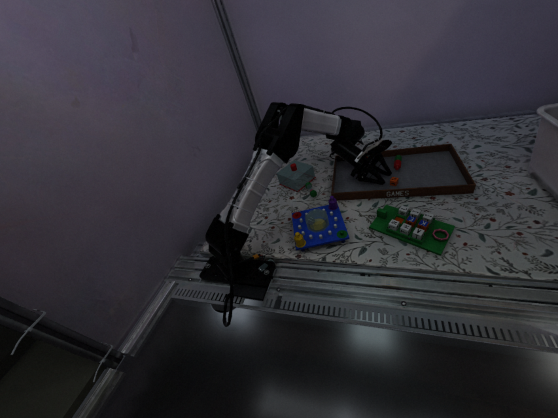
Q: What's the spatial distance between the point at (479, 53) and the green game board at (442, 234)?
A: 707 millimeters
Q: How far away does the point at (501, 123) sit from the point where this was shot?
A: 802 millimeters
Q: For this image, determine the depth of the green game board at (442, 234).
A: 538 millimeters
